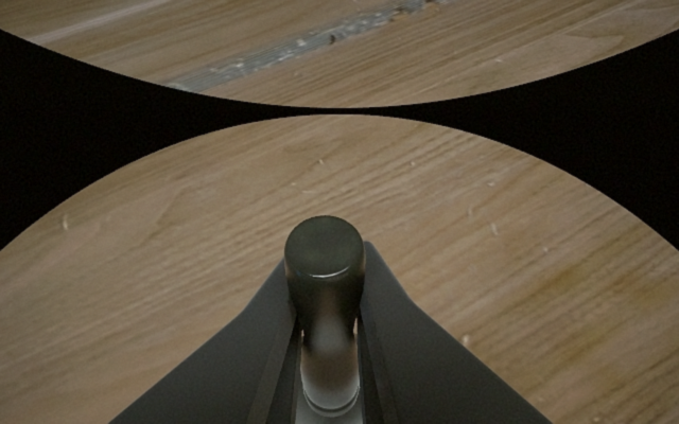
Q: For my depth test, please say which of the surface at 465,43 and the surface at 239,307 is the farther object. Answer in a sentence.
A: Seen from the camera, of the surface at 465,43 and the surface at 239,307 the further one is the surface at 465,43.
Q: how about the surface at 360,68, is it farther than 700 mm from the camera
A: no
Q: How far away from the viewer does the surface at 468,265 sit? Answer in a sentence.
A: The z-distance from the camera to the surface at 468,265 is 291 mm.
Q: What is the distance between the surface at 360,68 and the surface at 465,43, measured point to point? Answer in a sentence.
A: The real-world distance between the surface at 360,68 and the surface at 465,43 is approximately 76 mm.
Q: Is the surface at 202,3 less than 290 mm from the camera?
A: no
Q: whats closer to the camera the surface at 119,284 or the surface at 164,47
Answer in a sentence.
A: Comparing the surface at 119,284 and the surface at 164,47, the smaller distance from the camera belongs to the surface at 119,284.
